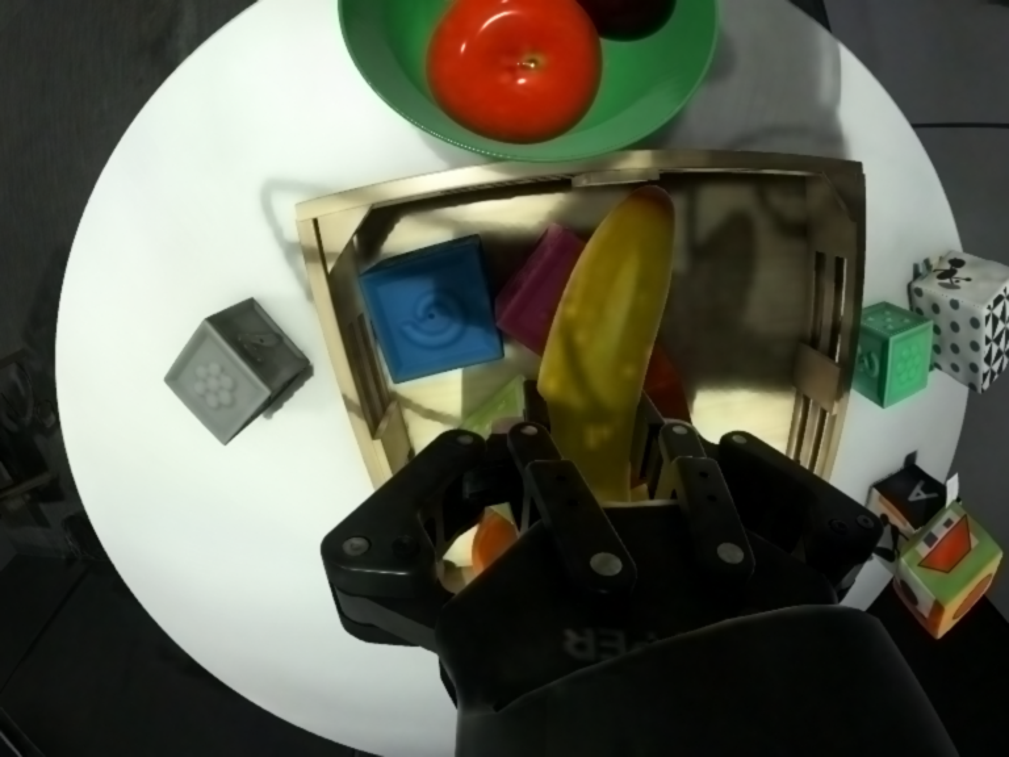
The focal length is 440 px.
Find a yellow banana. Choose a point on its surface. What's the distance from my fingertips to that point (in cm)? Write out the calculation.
Where the fingertips would meet: at (578, 402), depth ≈ 17.2 cm
Yellow banana: at (601, 388), depth ≈ 13.7 cm
Ahead = object depth - fingertip depth = 13.7 - 17.2 = -3.5 cm
Right of the fingertips ≈ 0.1 cm
Down from the fingertips ≈ -0.6 cm
Straight-line distance = √(ahead² + right² + down²) = √((-3.5)² + 0.1² + (-0.6)²) = 3.6 cm
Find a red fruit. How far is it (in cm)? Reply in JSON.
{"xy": [523, 82], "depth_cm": 14.0}
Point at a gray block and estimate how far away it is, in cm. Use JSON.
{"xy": [231, 339], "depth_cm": 20.6}
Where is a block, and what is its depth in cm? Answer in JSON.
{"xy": [951, 576], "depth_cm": 19.9}
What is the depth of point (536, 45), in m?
0.129
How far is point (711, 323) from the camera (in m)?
0.254
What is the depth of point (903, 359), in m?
0.216
